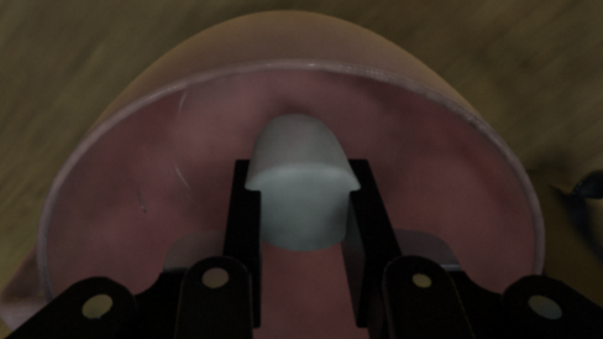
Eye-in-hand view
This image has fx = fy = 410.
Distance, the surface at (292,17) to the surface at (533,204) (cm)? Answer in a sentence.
The distance of the surface at (292,17) from the surface at (533,204) is about 7.2 cm.
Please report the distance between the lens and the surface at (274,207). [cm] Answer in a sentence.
The z-distance from the camera to the surface at (274,207) is 10.0 cm.
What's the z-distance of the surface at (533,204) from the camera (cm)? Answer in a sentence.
The camera is separated from the surface at (533,204) by 9.5 cm.
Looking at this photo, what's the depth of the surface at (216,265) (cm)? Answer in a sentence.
The surface at (216,265) appears at a camera distance of 7.4 cm.
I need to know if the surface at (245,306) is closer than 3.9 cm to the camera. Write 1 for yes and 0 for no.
0
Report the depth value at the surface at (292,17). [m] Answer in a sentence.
The camera is separated from the surface at (292,17) by 0.105 m.
